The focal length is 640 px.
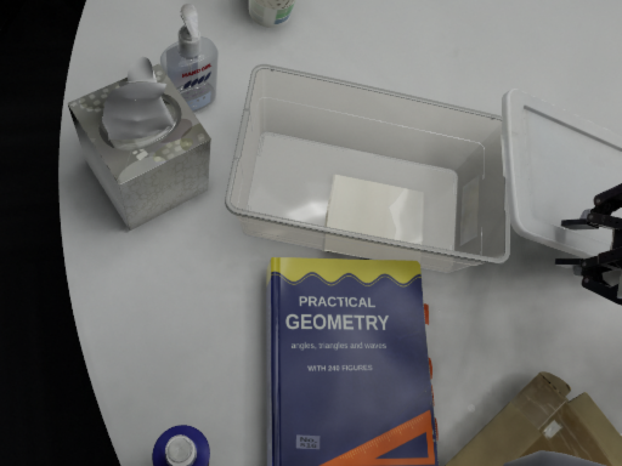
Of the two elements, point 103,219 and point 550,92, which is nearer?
point 103,219

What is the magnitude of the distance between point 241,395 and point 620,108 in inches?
28.30

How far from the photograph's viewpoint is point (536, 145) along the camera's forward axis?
800 mm

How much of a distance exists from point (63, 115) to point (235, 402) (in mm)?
425

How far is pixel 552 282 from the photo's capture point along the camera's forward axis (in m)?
0.852

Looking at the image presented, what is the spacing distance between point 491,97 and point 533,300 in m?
0.311

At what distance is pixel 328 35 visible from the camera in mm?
938

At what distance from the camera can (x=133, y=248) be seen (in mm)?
771

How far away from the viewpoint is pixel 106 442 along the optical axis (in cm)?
134.8

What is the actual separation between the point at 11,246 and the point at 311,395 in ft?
3.408

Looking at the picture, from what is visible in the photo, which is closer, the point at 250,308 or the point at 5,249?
the point at 250,308

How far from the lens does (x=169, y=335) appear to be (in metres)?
0.741

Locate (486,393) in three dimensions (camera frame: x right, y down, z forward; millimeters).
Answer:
(215, 197, 780)

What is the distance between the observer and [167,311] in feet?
2.462

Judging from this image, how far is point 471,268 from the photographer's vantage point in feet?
2.752

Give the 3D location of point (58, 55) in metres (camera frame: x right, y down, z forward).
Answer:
(-0.659, -0.465, 1.665)

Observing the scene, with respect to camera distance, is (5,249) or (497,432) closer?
(497,432)

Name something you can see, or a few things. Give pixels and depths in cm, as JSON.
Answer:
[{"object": "clear plastic box", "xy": [289, 149], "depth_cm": 85.4}, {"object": "grey tissue box", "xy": [174, 171], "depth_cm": 71.0}, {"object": "blue book", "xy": [369, 376], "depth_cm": 71.7}]
